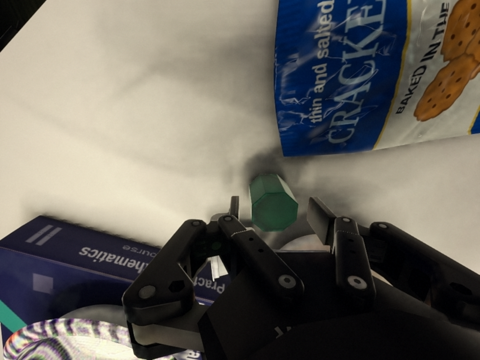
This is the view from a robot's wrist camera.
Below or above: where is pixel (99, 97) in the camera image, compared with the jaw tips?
above
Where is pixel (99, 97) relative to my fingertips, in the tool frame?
left: 14.2 centimetres / up: 8.6 centimetres / forward: 1.8 centimetres
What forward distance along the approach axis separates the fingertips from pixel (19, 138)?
2.1 centimetres
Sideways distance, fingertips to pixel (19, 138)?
left: 22.0 centimetres
